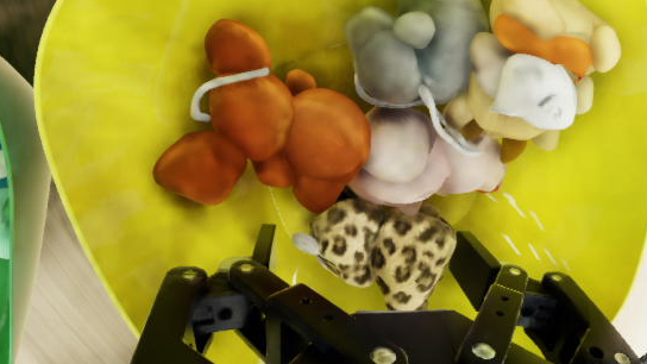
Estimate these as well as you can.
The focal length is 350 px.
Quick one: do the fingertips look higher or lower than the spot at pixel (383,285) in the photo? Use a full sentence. In the photo, the fingertips appear higher than the spot at pixel (383,285).
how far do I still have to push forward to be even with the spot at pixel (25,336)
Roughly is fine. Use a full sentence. The remaining forward travel before the fingers are even with the spot at pixel (25,336) is 2cm.
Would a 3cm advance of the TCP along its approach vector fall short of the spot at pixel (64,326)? no
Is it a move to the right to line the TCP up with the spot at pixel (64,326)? no
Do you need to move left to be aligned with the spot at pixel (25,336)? yes
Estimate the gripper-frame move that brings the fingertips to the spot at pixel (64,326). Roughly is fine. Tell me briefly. Move 22cm to the left, 9cm down and 2cm forward.
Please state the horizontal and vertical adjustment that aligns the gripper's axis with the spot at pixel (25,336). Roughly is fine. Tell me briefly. The gripper should go 28cm to the left and 11cm down.
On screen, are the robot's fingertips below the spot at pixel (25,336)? No.
